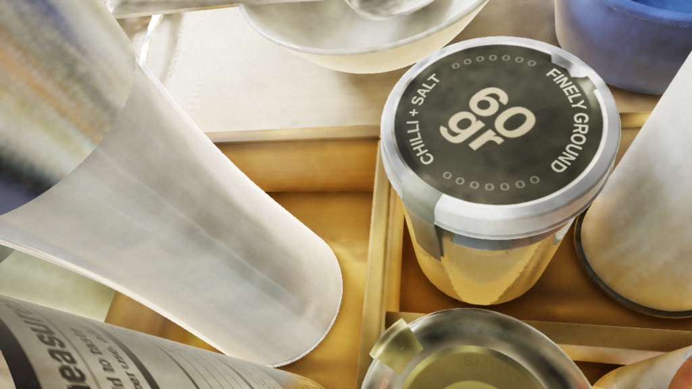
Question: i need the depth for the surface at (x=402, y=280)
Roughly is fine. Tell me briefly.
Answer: Somewhere near 17 cm.

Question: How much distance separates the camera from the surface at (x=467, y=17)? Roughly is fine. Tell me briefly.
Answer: Roughly 18 cm from the viewpoint.

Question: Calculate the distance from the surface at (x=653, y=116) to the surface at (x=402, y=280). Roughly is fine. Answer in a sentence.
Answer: The distance is about 10 cm.

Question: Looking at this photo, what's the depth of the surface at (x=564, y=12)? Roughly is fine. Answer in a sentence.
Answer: I'd estimate 20 cm.

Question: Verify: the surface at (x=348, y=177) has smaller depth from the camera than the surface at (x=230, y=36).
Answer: yes

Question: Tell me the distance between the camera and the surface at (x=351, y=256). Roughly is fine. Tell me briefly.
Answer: Close to 18 cm.

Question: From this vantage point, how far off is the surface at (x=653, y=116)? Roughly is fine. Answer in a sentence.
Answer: The depth is 10 cm.

